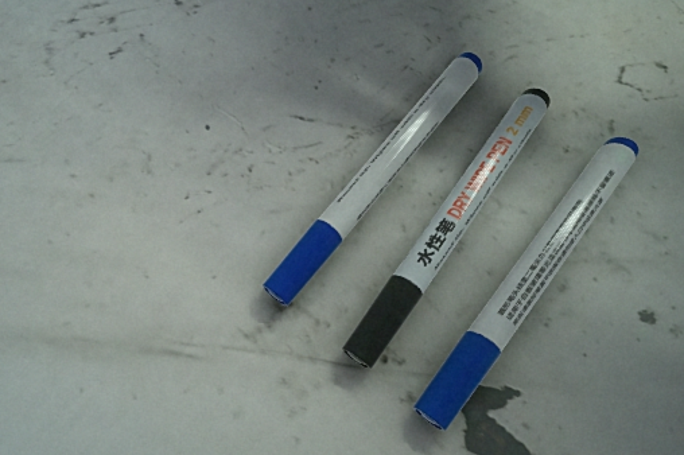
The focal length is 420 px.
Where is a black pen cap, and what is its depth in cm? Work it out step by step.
Position in the image: (389, 302)
Edge pixels: (354, 360), (410, 281)
Span in the image = sqrt((410 - 354)^2 + (360 - 281)^2) = 97 px
Real span: about 3.5 cm
Depth = focal length * real span / span in the image = 420 * 3.5 / 97 = 15.2 cm
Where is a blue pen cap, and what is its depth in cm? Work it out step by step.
Position in the image: (288, 276)
Edge pixels: (272, 297), (332, 227)
Span in the image = sqrt((332 - 272)^2 + (297 - 227)^2) = 92 px
Real span: about 3.5 cm
Depth = focal length * real span / span in the image = 420 * 3.5 / 92 = 16.0 cm
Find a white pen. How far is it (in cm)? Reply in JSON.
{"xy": [462, 207], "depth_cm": 16.1}
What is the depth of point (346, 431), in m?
0.154
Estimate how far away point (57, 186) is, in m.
0.192
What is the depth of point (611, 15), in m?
0.197
